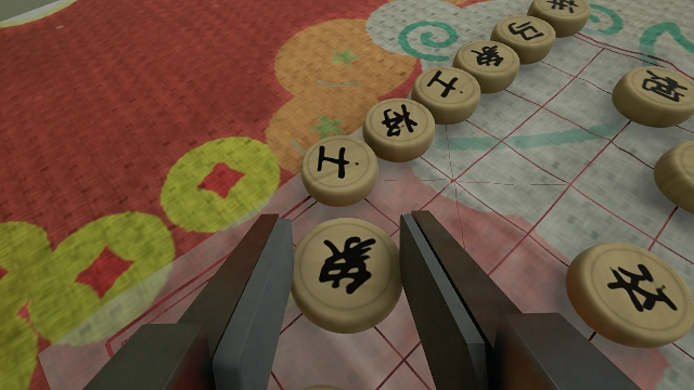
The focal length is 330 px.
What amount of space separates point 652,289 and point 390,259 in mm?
72

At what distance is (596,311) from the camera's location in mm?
87

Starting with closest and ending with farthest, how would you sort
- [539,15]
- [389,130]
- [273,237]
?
[273,237] → [389,130] → [539,15]

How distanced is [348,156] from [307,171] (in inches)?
0.63

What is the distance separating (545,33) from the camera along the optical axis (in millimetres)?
155

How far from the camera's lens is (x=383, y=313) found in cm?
7.4

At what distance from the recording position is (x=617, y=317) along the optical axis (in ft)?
0.28

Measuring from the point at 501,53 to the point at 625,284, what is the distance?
106mm

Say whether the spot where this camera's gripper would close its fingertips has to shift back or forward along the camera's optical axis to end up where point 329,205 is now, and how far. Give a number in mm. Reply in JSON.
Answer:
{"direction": "forward", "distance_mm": 39}

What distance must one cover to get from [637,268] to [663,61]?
0.400 ft

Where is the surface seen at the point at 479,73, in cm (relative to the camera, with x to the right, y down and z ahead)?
(5.7, -5.2, 14.2)

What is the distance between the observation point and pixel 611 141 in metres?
0.13

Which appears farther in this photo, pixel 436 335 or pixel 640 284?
pixel 640 284

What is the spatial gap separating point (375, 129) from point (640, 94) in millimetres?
105

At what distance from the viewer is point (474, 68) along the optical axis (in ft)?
0.47

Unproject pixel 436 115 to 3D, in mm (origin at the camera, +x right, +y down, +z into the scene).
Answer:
(37, -33, 135)

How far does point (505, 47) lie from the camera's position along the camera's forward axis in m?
0.15

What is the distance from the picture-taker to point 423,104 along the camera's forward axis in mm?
135

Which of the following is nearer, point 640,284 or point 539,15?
point 640,284

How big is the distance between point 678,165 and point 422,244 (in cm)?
11.1

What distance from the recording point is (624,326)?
84 mm

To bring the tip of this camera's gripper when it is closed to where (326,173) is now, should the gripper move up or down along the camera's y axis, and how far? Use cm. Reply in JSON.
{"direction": "up", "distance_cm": 1.9}

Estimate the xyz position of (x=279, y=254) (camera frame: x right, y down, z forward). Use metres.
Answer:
(-0.012, 0.011, 0.060)

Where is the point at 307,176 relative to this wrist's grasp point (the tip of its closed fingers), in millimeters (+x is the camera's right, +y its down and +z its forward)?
(-14, -18, 37)

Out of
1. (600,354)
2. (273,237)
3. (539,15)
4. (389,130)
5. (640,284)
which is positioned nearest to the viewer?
(600,354)

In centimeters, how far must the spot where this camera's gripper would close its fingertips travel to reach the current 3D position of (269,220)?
1.9

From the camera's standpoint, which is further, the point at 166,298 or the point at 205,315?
the point at 166,298
